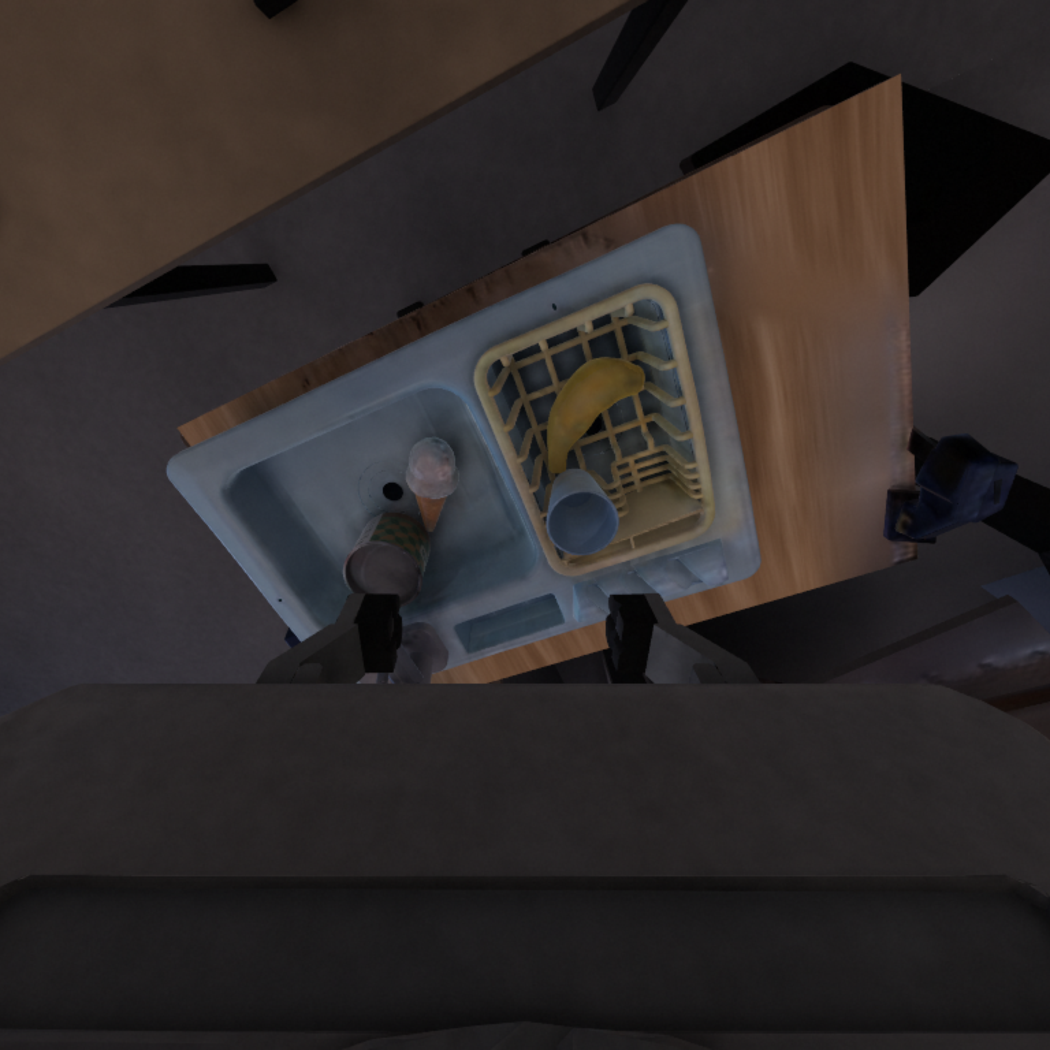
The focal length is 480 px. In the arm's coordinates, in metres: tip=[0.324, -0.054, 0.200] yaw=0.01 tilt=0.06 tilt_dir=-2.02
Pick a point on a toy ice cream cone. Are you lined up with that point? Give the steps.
Toy ice cream cone: at (425, 477)
Spot straight below the gripper: (506, 399)
Gap right in the picture ≈ -0.061 m
Gap up in the picture ≈ -0.050 m
Picture right, in the arm's axes = (cos(yaw), sin(yaw)) = (cos(0.01), sin(0.01)) = (1.000, 0.010)
Picture up, in the arm's axes = (-sin(yaw), cos(yaw)) = (-0.010, 1.000)
Move = gap right × picture right + gap up × picture up = -0.061 × (1.000, 0.010) + (-0.050) × (-0.010, 1.000) = (-0.060, -0.051) m
New position = tip + move = (0.324, -0.054) + (-0.060, -0.051) = (0.264, -0.105) m
Distance to move = √((-0.060)² + (-0.051)²) = 0.079 m
Lined up (within 0.02 m)? 0.079 ≥ 0.02, so no
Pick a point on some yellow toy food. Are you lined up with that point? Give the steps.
Yellow toy food: at (599, 382)
Spot straight below the gripper: (506, 399)
Gap right in the picture ≈ 0.064 m
Gap up in the picture ≈ 0.022 m
Picture right, in the arm's axes = (cos(yaw), sin(yaw)) = (cos(0.01), sin(0.01)) = (1.000, 0.010)
Picture up, in the arm's axes = (-sin(yaw), cos(yaw)) = (-0.010, 1.000)
Move = gap right × picture right + gap up × picture up = 0.064 × (1.000, 0.010) + 0.022 × (-0.010, 1.000) = (0.064, 0.023) m
New position = tip + move = (0.324, -0.054) + (0.064, 0.023) = (0.388, -0.031) m
Distance to move = √(0.064² + 0.023²) = 0.068 m
Lined up (within 0.02 m)? 0.068 ≥ 0.02, so no
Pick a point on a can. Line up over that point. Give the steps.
Can: at (402, 533)
Spot straight below the gripper: (506, 399)
Gap right in the picture ≈ -0.084 m
Gap up in the picture ≈ -0.105 m
Picture right, in the arm's axes = (cos(yaw), sin(yaw)) = (cos(0.01), sin(0.01)) = (1.000, 0.010)
Picture up, in the arm's axes = (-sin(yaw), cos(yaw)) = (-0.010, 1.000)
Move = gap right × picture right + gap up × picture up = -0.084 × (1.000, 0.010) + (-0.105) × (-0.010, 1.000) = (-0.083, -0.106) m
New position = tip + move = (0.324, -0.054) + (-0.083, -0.106) = (0.241, -0.160) m
Distance to move = √((-0.083)² + (-0.106)²) = 0.135 m
Lined up already (within 0.02 m)? 0.135 ≥ 0.02, so no
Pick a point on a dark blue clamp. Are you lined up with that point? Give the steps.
Dark blue clamp: at (954, 492)
Spot straight below the gripper: (506, 399)
Gap right in the picture ≈ 0.341 m
Gap up in the picture ≈ -0.058 m
Picture right, in the arm's axes = (cos(yaw), sin(yaw)) = (cos(0.01), sin(0.01)) = (1.000, 0.010)
Picture up, in the arm's axes = (-sin(yaw), cos(yaw)) = (-0.010, 1.000)
Move = gap right × picture right + gap up × picture up = 0.341 × (1.000, 0.010) + (-0.058) × (-0.010, 1.000) = (0.342, -0.055) m
New position = tip + move = (0.324, -0.054) + (0.342, -0.055) = (0.666, -0.109) m
Distance to move = √(0.342² + (-0.055)²) = 0.346 m
Lined up (within 0.02 m)? 0.346 ≥ 0.02, so no
